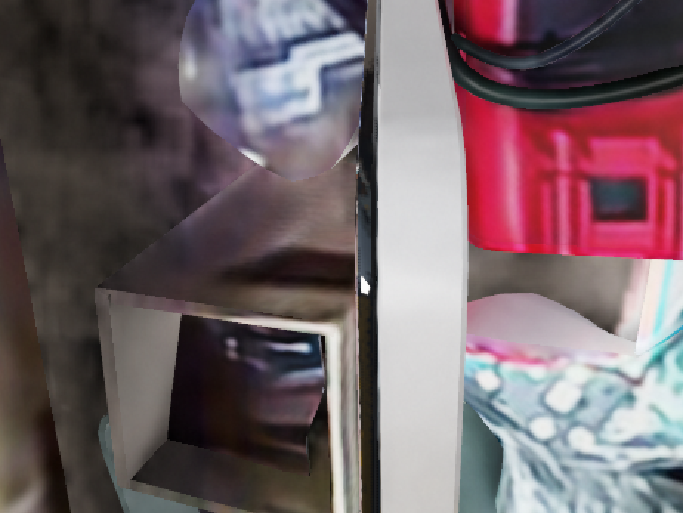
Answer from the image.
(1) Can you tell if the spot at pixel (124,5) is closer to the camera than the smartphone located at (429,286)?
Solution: No
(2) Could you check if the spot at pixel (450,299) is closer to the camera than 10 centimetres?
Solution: Yes
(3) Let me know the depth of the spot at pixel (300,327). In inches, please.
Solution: The depth is 9.6 inches.
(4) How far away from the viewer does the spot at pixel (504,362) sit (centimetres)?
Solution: It's roughly 29.4 centimetres from the lens.
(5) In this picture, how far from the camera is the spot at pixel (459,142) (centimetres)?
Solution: It's about 6.6 centimetres away.
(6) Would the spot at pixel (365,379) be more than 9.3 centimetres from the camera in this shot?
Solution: No
